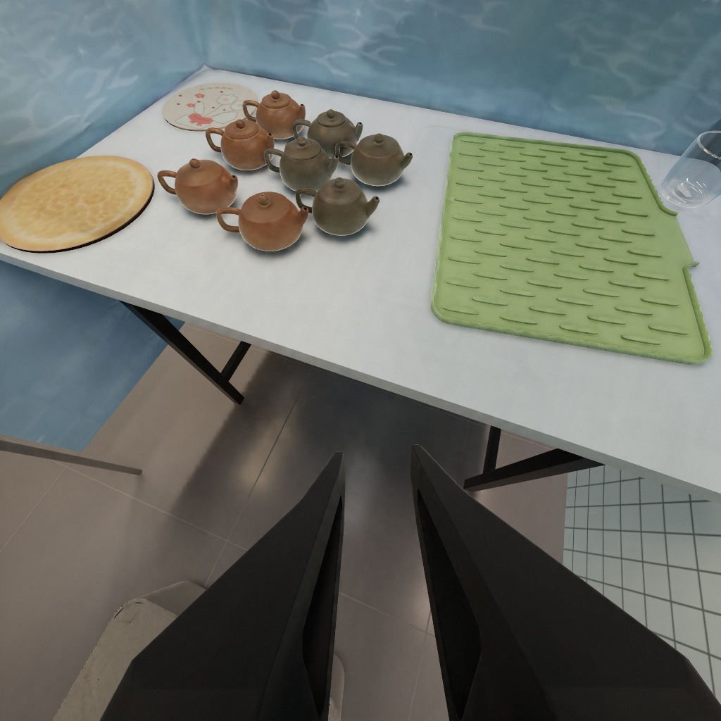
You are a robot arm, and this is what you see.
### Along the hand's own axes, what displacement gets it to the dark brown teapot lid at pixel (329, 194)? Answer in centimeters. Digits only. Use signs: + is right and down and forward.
(-4.8, -10.5, 33.9)

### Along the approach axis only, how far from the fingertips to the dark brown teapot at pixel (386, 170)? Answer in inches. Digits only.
16.4

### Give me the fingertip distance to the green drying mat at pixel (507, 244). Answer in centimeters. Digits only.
38.9

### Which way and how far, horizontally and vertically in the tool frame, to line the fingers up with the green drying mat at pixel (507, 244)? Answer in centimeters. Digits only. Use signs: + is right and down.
(18.2, -4.7)

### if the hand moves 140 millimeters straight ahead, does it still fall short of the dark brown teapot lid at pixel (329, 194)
Yes.

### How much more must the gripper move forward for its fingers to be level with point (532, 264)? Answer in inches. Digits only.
12.4

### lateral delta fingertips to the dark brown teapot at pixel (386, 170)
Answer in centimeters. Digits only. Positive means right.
2.6

